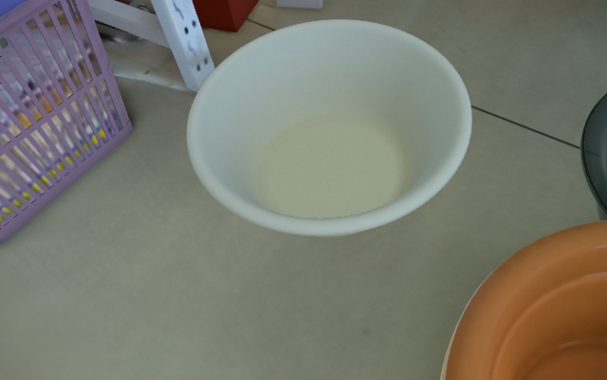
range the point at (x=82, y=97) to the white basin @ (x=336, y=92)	0.310 m
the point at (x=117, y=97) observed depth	0.604 m
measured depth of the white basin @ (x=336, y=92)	0.616 m
